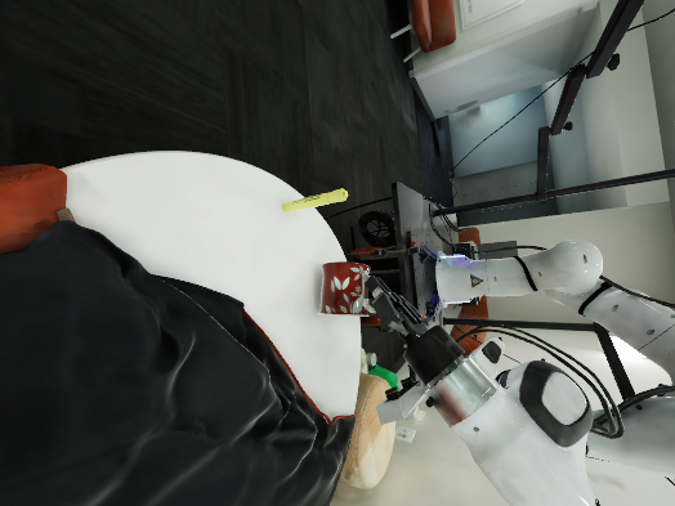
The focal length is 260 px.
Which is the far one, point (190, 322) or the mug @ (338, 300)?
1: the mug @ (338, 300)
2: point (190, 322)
1
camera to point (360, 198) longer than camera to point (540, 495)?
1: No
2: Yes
2
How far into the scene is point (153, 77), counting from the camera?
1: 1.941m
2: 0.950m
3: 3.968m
2
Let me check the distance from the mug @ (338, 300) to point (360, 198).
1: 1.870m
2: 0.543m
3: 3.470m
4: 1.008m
1
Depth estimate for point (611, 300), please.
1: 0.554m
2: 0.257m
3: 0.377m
1
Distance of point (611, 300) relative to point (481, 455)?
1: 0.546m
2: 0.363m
1
